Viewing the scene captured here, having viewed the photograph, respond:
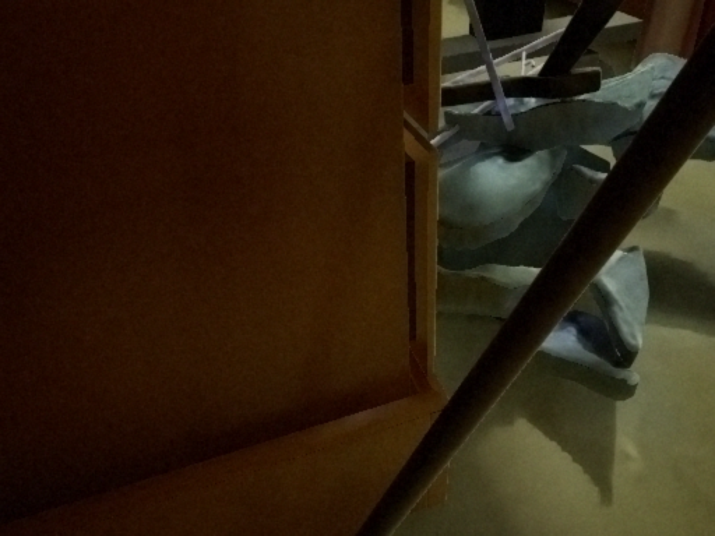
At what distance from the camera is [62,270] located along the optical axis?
8.41 inches

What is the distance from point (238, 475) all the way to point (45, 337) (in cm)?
12.8

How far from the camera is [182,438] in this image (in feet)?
0.958

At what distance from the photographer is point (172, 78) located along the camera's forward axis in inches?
7.30

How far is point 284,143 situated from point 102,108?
0.211 feet

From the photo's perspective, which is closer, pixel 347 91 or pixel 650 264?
pixel 347 91

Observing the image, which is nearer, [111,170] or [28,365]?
[111,170]

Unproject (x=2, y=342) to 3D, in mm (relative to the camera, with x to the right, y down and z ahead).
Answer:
(-147, 31, 224)

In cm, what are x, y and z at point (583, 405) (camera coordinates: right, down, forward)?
(18.8, 11.5, 45.3)

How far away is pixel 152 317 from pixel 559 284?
0.557ft

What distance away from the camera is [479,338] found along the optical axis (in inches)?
20.50

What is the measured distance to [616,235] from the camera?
0.157 m

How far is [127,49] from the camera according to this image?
176 mm

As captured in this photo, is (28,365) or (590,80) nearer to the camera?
(28,365)

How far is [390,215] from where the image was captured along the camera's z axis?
248mm

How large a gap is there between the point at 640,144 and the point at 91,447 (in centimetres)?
27.6

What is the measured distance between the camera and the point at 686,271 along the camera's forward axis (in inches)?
22.56
